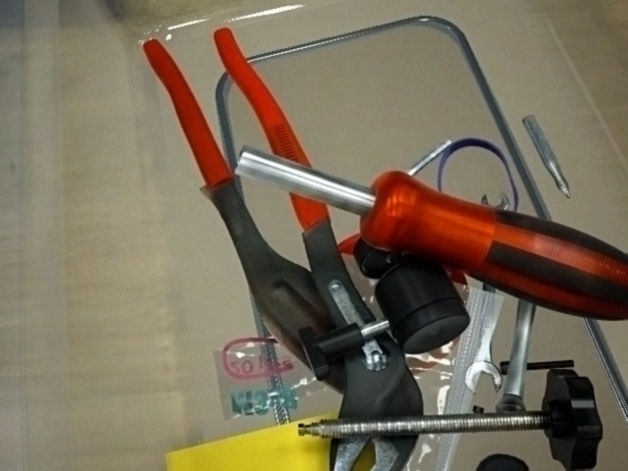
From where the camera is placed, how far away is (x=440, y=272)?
0.885 feet

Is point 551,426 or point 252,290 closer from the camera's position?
point 551,426

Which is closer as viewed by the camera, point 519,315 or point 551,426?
point 551,426

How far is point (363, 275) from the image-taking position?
291 mm

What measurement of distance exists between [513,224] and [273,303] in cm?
9.8

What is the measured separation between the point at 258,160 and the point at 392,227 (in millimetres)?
51

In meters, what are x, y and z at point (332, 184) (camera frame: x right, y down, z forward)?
(0.006, -0.017, 0.254)

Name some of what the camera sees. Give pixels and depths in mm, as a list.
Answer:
- red-black screwdriver (539, 272): 260 mm
- long thumb screw (582, 436): 240 mm
- steel hex key (416, 167): 324 mm

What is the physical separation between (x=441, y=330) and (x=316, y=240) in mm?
64

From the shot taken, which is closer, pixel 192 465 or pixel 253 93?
pixel 192 465

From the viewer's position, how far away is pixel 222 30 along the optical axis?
0.368 m

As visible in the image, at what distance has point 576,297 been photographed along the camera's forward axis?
0.870ft

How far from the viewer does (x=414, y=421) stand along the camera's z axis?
0.254m

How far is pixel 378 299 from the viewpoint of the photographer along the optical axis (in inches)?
10.87

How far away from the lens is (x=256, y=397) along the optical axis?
0.286 meters

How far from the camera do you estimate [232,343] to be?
0.974 feet

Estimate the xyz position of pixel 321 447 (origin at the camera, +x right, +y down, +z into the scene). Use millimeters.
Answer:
(3, 78, 268)

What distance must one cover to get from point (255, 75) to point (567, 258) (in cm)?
17.0
